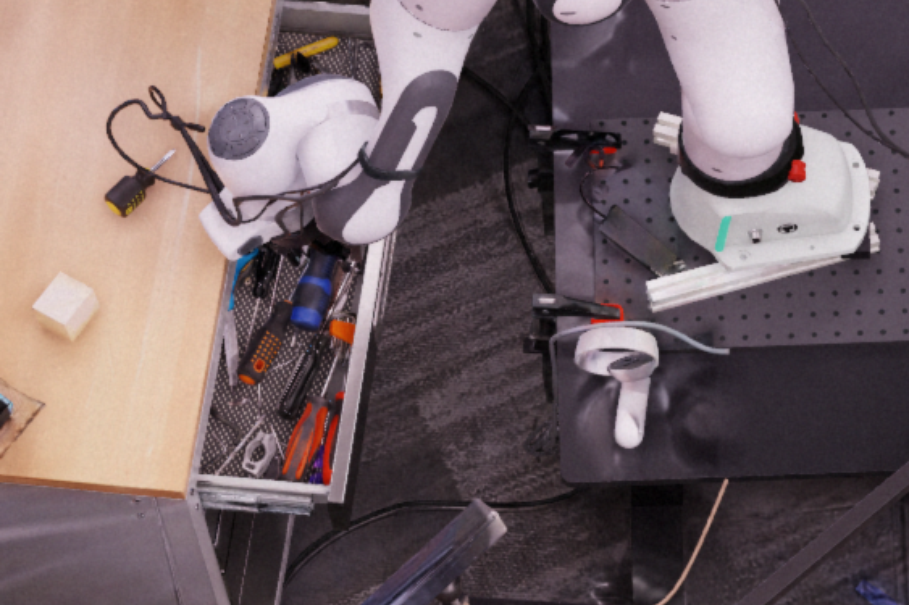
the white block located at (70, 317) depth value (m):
4.0
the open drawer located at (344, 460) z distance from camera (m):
4.1
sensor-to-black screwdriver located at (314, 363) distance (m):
4.2
